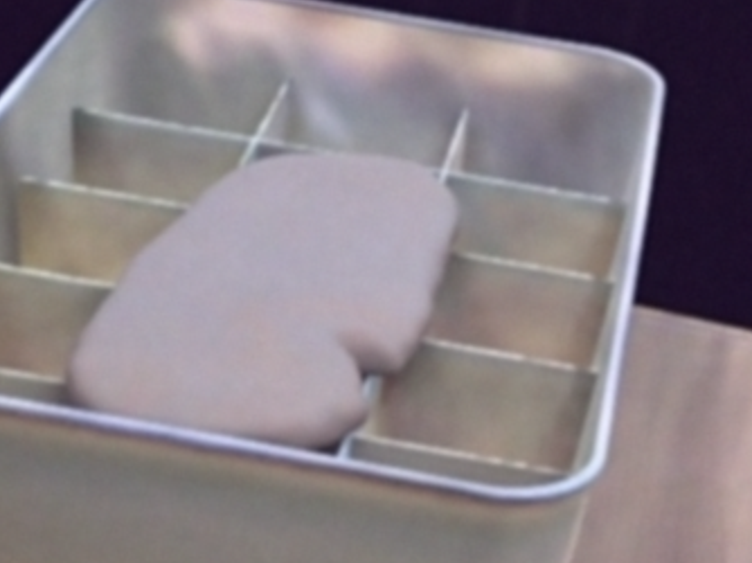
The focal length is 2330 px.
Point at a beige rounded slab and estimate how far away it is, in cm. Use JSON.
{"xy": [282, 271], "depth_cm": 66.4}
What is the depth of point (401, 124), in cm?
82.0
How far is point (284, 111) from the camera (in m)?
0.816
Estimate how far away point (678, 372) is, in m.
0.763
